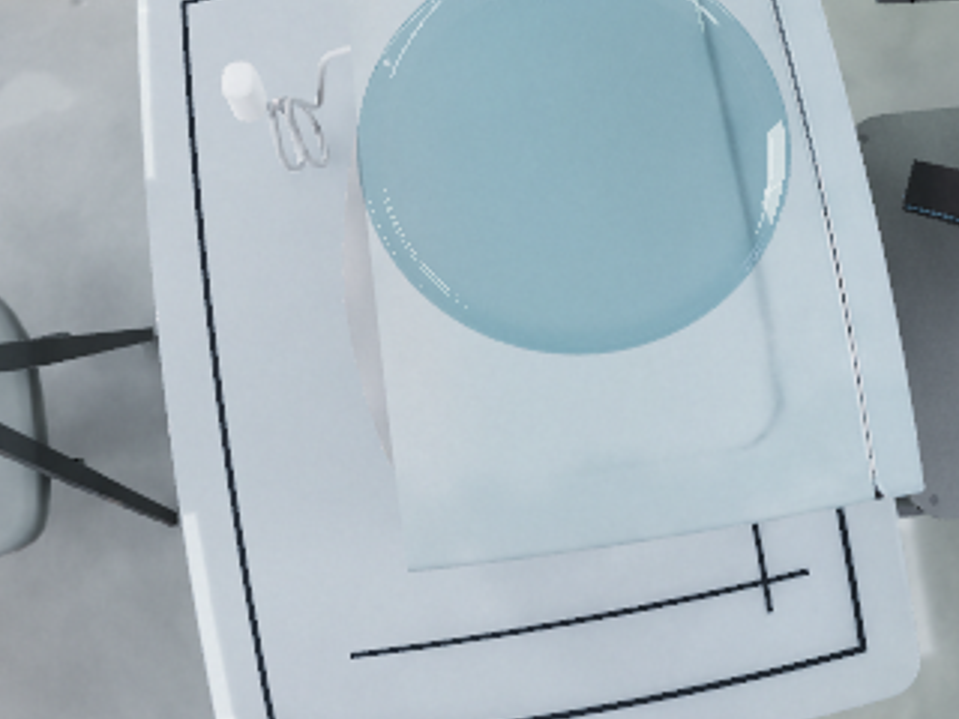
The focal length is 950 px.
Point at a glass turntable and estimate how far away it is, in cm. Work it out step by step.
Location: (609, 199)
Edge pixels: (356, 152), (791, 152)
Size in the image = 791 − 356 = 435 px
Actual size ≈ 24.8 cm
Distance = focal length × actual size ÷ size in the image = 950 × 24.8 ÷ 435 = 54.2 cm
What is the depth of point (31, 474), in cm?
115.1
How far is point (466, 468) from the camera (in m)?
0.515
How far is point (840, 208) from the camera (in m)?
0.529
